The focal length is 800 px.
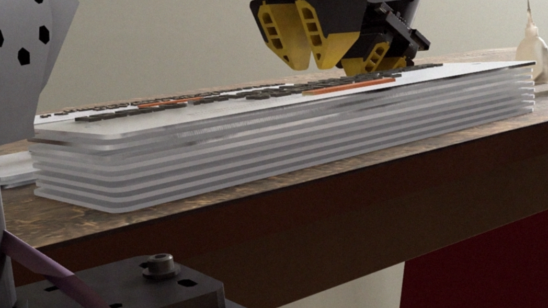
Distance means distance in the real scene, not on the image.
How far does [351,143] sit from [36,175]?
234 mm

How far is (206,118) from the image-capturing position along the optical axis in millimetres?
524

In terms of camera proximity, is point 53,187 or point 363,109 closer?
point 53,187

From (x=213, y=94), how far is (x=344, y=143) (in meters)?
0.589

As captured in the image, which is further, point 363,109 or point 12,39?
point 363,109

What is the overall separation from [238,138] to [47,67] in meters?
0.281

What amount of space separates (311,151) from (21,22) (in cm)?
35.5

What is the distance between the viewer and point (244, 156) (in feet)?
1.836

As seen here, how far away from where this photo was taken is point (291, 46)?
0.673 m

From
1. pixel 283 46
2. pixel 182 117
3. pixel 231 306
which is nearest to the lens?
pixel 231 306

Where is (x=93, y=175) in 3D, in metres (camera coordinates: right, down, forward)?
(-0.113, 0.014, 0.504)

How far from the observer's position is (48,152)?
1.790 feet

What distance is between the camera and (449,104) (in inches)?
27.47

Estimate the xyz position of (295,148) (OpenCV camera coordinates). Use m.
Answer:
(0.016, -0.004, 0.573)

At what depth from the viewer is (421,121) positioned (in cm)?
66.2

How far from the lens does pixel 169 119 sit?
540mm

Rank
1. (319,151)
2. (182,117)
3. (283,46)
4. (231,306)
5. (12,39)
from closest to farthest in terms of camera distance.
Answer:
1. (12,39)
2. (231,306)
3. (182,117)
4. (319,151)
5. (283,46)

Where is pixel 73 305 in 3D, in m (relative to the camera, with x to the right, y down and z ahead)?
(-0.072, 0.055, 0.290)

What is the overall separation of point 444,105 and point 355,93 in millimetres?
119

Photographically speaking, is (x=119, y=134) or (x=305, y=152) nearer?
(x=119, y=134)

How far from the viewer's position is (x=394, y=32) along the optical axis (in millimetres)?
944

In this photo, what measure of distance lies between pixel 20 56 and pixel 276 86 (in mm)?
984

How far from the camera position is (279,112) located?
583 mm
